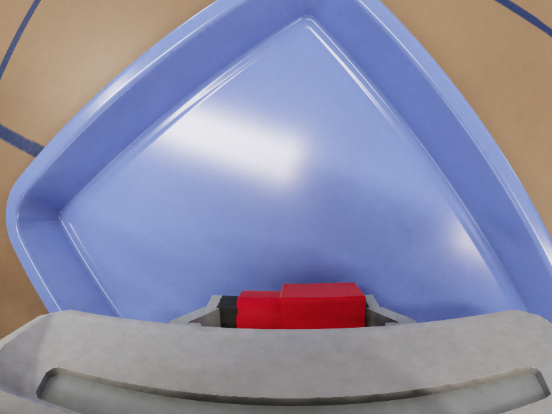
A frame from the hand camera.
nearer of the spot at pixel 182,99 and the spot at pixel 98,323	spot at pixel 98,323
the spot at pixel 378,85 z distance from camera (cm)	17.9
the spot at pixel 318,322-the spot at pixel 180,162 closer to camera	spot at pixel 318,322
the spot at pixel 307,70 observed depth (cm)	18.4
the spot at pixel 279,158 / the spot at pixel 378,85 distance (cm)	7.3
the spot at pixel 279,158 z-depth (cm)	18.5
